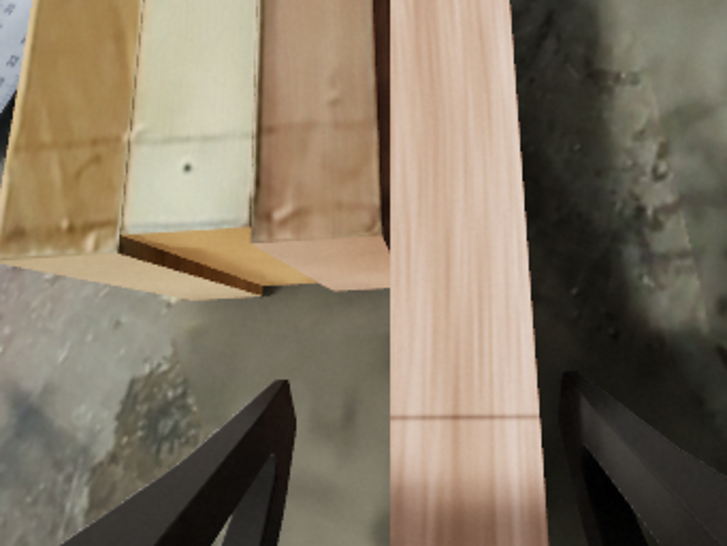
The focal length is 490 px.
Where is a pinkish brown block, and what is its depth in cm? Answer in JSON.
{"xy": [461, 129], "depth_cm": 9.2}
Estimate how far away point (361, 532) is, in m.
0.147
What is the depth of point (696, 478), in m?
0.065
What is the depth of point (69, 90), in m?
0.098
